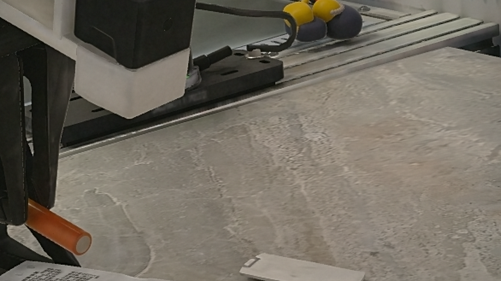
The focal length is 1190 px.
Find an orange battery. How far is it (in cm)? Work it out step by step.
Pixel: (47, 225)
Edge pixels: (49, 239), (62, 217)
Apparent span = sqrt((62 - 49)^2 + (239 - 217)^2) = 26 px
True span: about 1.0 cm
Depth = focal length * true span / apparent span = 1190 * 1.0 / 26 = 45.8 cm
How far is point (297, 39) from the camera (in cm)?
99.0
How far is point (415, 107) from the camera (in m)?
0.826
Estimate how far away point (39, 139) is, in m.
0.485
